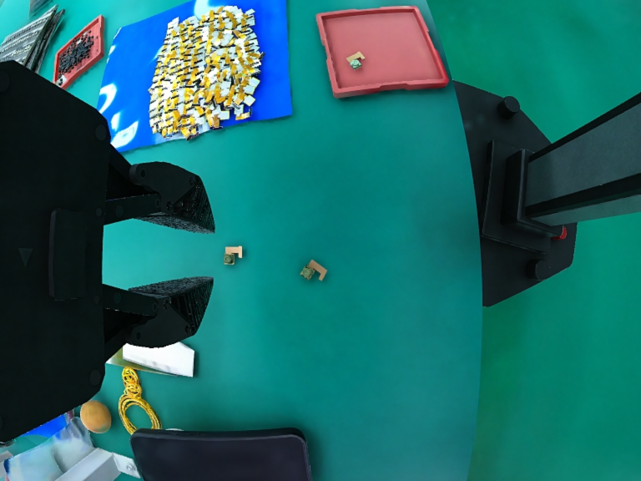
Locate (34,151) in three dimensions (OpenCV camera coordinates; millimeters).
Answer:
(-62, -19, 41)

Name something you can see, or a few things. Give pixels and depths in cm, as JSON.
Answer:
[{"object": "red tray", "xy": [98, 26], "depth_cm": 25.5}]

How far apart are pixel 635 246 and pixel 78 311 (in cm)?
177.3

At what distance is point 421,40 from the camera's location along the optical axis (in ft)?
0.733

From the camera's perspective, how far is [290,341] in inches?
8.92

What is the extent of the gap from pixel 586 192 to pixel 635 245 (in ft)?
3.964

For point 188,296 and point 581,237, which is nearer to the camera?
point 188,296

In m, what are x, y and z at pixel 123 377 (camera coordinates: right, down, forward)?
(-0.198, 0.137, 0.231)

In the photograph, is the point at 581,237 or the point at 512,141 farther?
the point at 581,237

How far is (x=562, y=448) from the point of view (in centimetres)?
84.2

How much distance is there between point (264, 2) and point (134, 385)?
415 millimetres

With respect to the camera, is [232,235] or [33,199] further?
[232,235]

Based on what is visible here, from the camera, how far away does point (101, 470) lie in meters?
0.199

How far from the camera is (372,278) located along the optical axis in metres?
0.224

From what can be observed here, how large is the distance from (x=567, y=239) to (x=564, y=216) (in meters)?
0.285

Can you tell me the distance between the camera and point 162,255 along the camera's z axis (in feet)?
0.782

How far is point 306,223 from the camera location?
0.753 ft

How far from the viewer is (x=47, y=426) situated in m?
0.222
